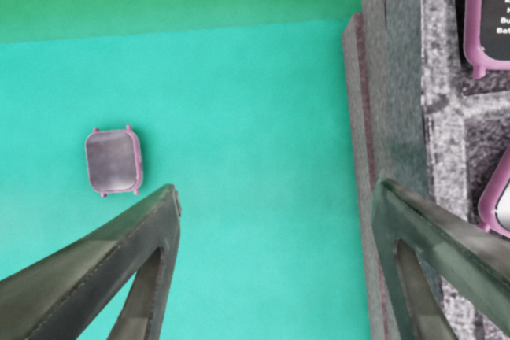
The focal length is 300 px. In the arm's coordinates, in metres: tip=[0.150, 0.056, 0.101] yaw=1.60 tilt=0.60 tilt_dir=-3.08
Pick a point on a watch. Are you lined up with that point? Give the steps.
Watch: pixel (110, 168)
Where the gripper would land if it went straight down: (274, 172)
Error right in the image ≈ -0.116 m
Error up in the image ≈ 0.004 m
Image right, in the arm's axes = (cos(yaw), sin(yaw)) = (cos(1.60), sin(1.60)) = (-0.029, 1.000)
Image up, in the arm's axes = (-sin(yaw), cos(yaw)) = (-1.000, -0.029)
Move = error right · image right + error up · image up = -0.116 · (-0.029, 1.000) + 0.004 · (-1.000, -0.029) = (-0.001, -0.116) m
New position = tip + move = (0.150, 0.056) + (-0.001, -0.116) = (0.149, -0.060) m
Distance to move = √((-0.001)² + (-0.116)²) = 0.116 m
Lined up (within 0.02 m)? 0.116 ≥ 0.02, so no
